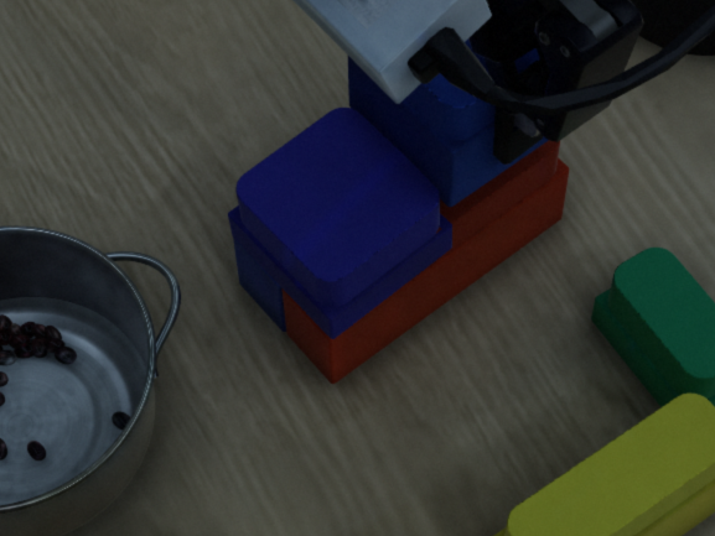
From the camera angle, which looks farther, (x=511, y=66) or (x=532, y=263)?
(x=532, y=263)

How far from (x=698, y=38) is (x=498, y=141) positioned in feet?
0.634

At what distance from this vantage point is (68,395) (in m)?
0.700

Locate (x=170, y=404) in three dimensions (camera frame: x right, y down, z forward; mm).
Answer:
(-76, 55, 699)

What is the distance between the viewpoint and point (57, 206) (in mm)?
749

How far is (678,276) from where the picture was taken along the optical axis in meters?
0.680

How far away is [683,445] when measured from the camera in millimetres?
622

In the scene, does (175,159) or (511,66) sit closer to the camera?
(511,66)

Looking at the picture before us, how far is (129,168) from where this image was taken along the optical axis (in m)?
0.758

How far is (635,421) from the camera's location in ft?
2.270

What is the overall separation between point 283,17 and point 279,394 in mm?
194

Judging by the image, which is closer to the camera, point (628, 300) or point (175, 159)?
point (628, 300)

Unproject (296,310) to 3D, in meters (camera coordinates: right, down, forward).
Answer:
(-0.024, 0.017, 0.681)

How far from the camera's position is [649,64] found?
17.49 inches

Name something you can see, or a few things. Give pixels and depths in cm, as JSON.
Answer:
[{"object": "small green block", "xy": [688, 334], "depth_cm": 66.7}, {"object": "long red block", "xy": [507, 229], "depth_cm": 70.8}, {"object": "dark purple blue block", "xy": [320, 230], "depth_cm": 64.8}, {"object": "metal pot", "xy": [25, 260], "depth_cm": 69.2}]

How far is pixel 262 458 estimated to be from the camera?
0.686m

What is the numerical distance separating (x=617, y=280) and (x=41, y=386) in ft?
0.772

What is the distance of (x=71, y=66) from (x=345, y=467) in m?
0.235
